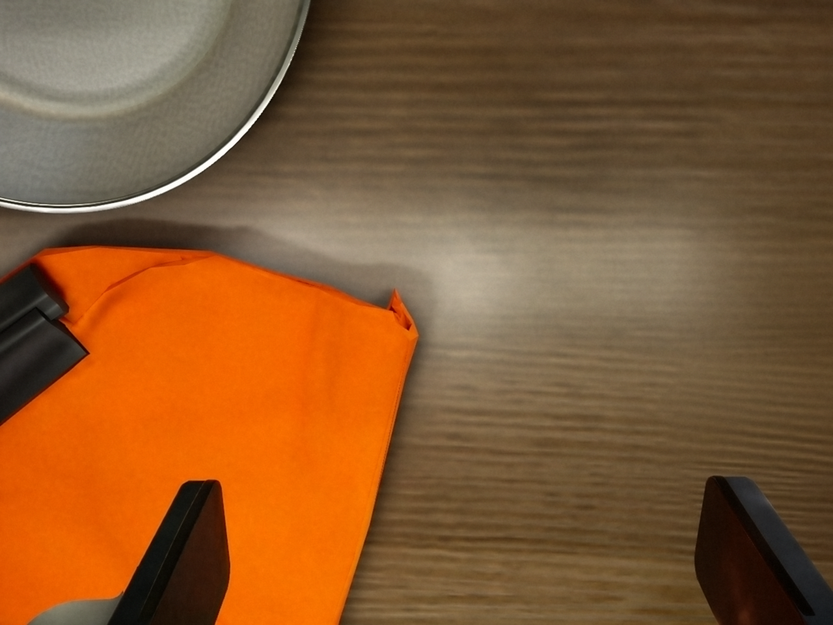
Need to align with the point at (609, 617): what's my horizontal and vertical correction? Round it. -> Right 6 cm and down 11 cm
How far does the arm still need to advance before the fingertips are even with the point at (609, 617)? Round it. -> 8 cm
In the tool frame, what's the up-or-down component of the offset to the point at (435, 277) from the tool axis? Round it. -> Up 2 cm
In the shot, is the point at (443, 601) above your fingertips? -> No
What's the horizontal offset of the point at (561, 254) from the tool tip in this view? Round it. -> Right 3 cm
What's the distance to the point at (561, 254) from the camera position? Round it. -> 21 cm
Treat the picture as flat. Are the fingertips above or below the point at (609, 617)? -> Above
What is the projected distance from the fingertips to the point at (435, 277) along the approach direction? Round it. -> 8 cm
